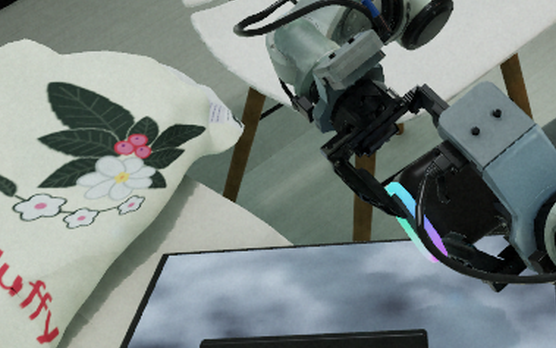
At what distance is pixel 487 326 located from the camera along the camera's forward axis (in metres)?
1.12

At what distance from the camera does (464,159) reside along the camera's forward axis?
874 mm

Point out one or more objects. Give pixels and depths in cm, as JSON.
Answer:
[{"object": "monitor", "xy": [255, 345], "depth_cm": 101.5}]

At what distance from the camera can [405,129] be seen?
2.23 m

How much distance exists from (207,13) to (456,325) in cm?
75.8

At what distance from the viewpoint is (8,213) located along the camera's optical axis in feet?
4.36

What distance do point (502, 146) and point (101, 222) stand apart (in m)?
0.56

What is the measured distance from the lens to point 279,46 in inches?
43.95

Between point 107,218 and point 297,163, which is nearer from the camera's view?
point 107,218

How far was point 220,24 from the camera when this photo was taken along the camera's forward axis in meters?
1.76

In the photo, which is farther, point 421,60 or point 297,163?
point 297,163

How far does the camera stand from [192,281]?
4.164 feet

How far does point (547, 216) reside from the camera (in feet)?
2.79

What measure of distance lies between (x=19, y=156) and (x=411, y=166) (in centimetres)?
52.7

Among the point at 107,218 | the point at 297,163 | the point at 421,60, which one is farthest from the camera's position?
the point at 297,163

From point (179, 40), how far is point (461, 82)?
1.11 meters

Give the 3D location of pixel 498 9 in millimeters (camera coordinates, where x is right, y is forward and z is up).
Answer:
(277, 1664, 207)

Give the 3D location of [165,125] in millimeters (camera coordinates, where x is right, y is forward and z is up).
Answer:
(-122, 1409, 52)
